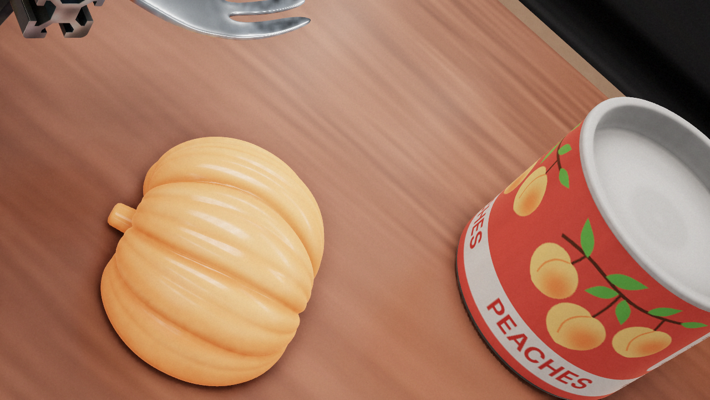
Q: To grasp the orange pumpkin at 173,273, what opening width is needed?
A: I'd put it at 49 millimeters.
